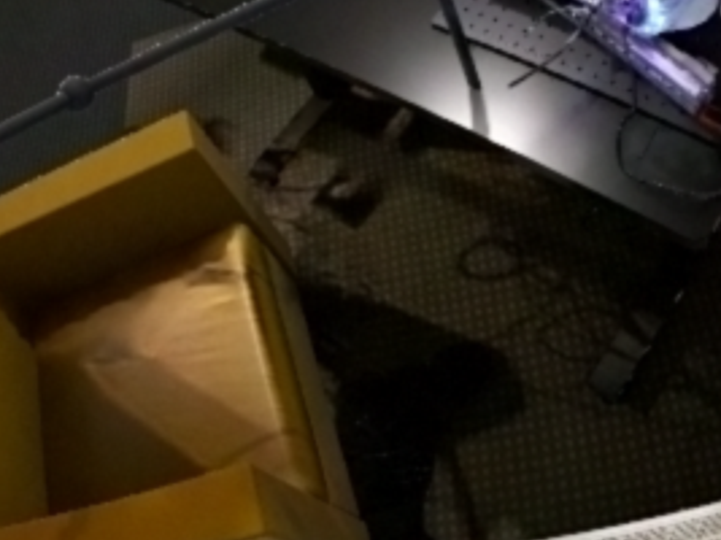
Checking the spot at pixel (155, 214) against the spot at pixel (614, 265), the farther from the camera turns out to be the spot at pixel (614, 265).
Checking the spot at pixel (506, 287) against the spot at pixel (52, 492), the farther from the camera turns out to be the spot at pixel (506, 287).
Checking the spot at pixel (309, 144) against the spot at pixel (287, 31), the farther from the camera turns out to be the spot at pixel (309, 144).
